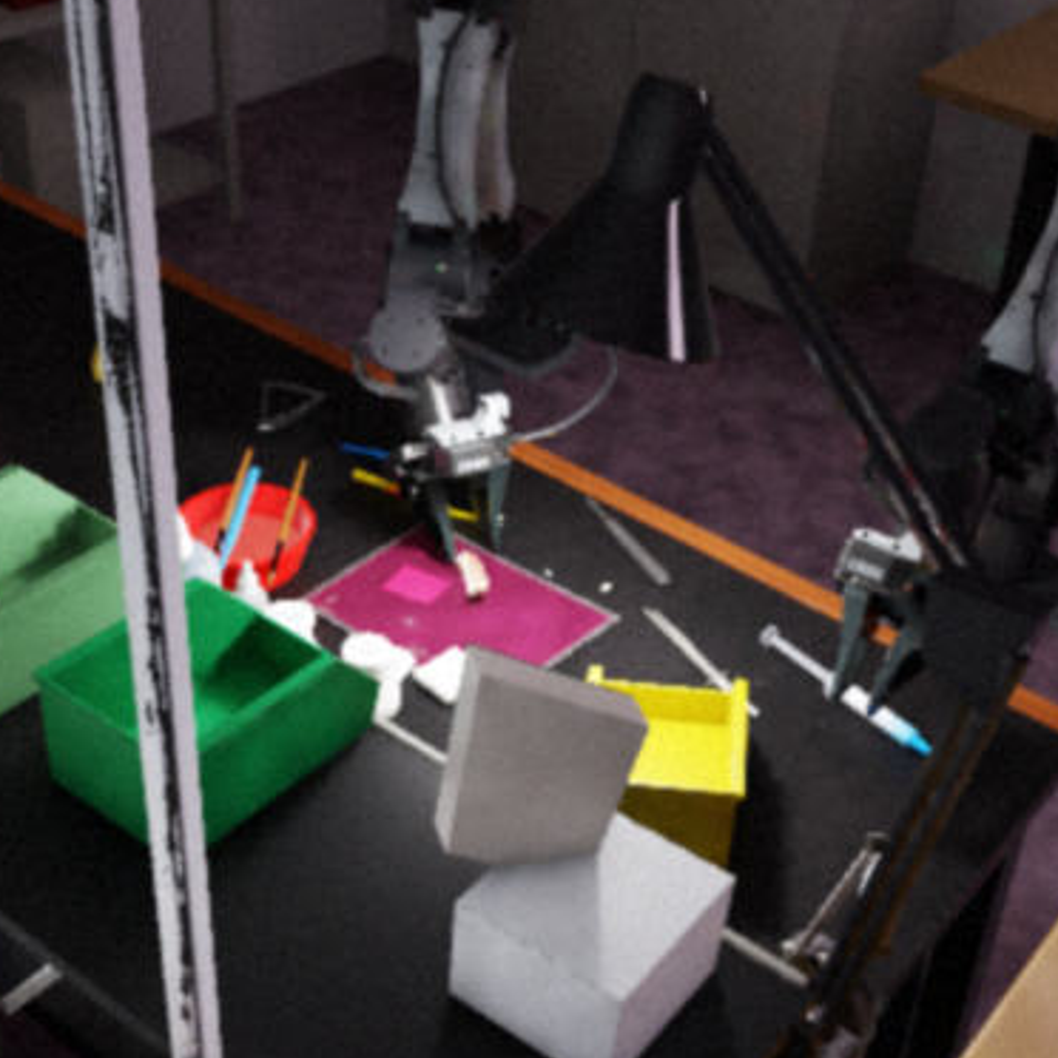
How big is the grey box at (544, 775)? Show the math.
Physical span ≈ 9.2 cm
Opposite edges: (449, 744), (619, 799)
Span in pixels = √((619 - 449)² + (799 - 744)²) = 179 px
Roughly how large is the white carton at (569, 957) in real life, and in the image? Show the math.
Physical span ≈ 12.4 cm
Opposite edges: (517, 1036), (654, 832)
Span in pixels = √((654 - 517)² + (1036 - 832)²) = 246 px
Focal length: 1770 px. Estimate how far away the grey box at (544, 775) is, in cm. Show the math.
Depth = focal length · physical span / span in pixels = 1770 · 9.2 / 179 = 91.0 cm
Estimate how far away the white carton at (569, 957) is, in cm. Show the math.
Depth = focal length · physical span / span in pixels = 1770 · 12.4 / 246 = 89.2 cm
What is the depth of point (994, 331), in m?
1.354
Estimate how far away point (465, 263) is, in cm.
149.8
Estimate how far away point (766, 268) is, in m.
1.109
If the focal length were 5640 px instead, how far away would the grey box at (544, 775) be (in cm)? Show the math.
Depth = focal length · physical span / span in pixels = 5640 · 9.2 / 179 = 289.9 cm
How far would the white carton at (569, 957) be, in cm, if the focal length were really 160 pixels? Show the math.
Depth = focal length · physical span / span in pixels = 160 · 12.4 / 246 = 8.1 cm
